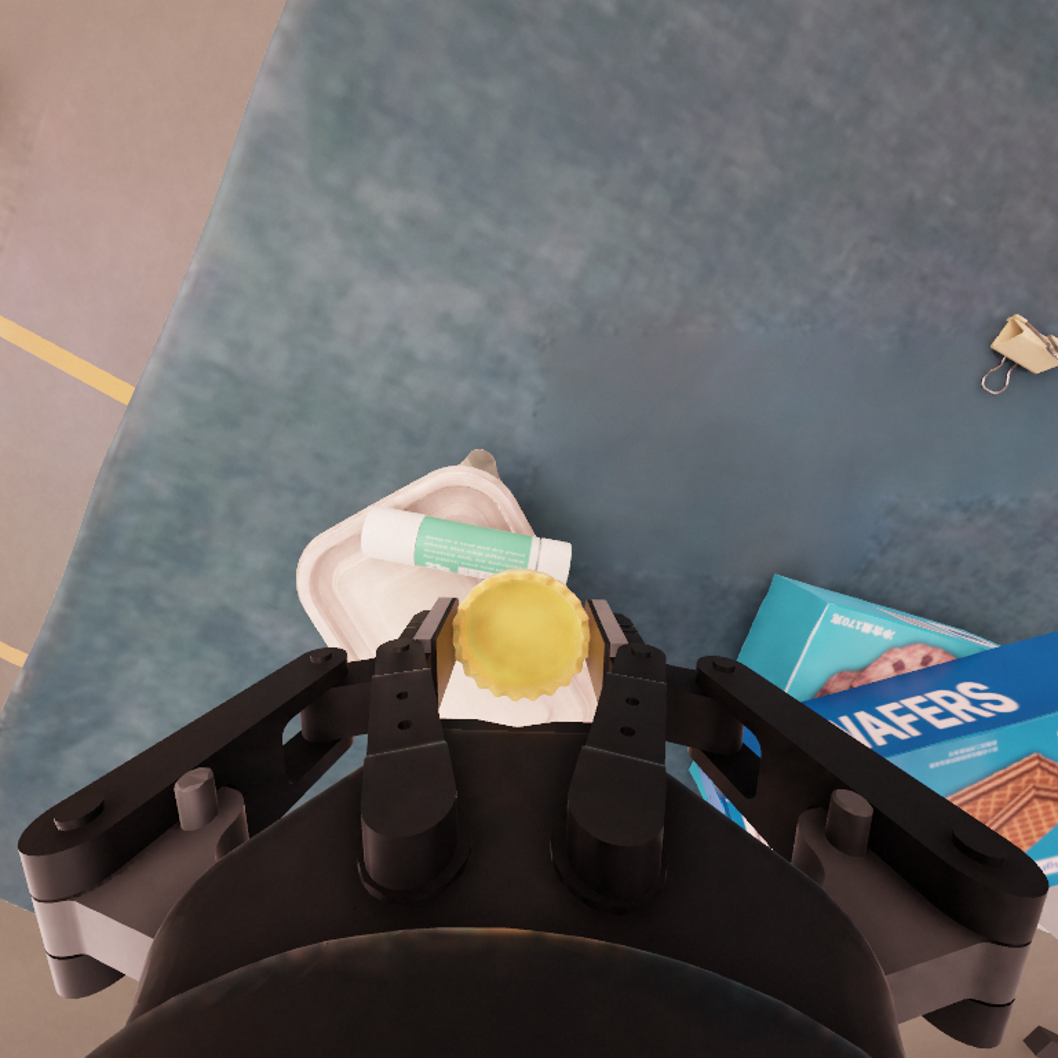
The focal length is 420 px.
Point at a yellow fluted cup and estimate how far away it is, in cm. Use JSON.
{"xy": [515, 633], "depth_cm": 14.9}
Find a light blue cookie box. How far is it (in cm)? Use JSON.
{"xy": [823, 631], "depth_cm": 23.3}
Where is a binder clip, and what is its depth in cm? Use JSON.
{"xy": [1020, 346], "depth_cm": 24.0}
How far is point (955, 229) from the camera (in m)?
0.239
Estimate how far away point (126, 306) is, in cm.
94.5
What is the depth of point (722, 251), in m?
0.245
